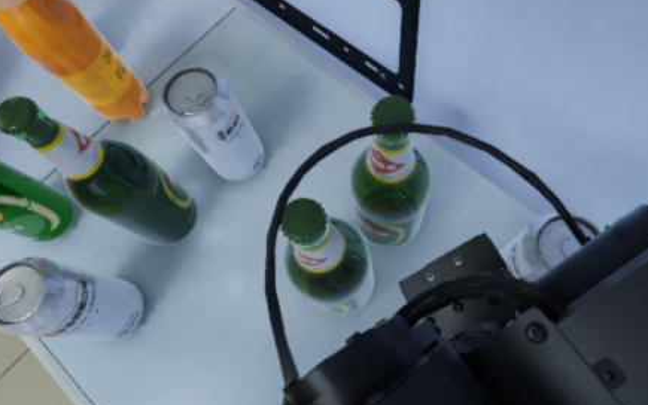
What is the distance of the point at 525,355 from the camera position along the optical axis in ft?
0.45

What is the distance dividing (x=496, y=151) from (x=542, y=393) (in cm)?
16.6

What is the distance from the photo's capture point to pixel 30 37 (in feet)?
1.50

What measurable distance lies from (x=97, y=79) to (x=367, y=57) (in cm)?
32.0

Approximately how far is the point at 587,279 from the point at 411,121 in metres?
0.17

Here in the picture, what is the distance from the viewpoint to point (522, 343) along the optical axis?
0.14m

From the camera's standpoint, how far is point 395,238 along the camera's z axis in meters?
0.49

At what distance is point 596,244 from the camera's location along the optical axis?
16.0cm

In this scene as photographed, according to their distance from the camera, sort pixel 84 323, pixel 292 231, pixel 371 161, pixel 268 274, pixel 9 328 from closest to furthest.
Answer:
1. pixel 268 274
2. pixel 292 231
3. pixel 371 161
4. pixel 9 328
5. pixel 84 323

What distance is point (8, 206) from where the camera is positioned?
50.1cm

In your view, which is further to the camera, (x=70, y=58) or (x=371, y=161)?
(x=70, y=58)

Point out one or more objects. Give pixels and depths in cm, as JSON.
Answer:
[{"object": "soda bottle", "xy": [105, 79], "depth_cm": 54.4}, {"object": "black wall bracket", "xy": [355, 58], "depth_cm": 62.2}, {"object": "green beer bottle", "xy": [131, 189], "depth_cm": 44.2}]

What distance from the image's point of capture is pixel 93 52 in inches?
20.11

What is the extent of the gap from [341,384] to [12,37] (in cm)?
50.8

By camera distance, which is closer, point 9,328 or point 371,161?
point 371,161

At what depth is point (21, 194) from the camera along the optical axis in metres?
0.51

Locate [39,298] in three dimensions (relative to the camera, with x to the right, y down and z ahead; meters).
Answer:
(-0.236, 0.079, 0.404)

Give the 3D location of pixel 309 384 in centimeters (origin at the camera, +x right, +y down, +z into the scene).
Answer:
(-0.3, 4.4, 11.5)
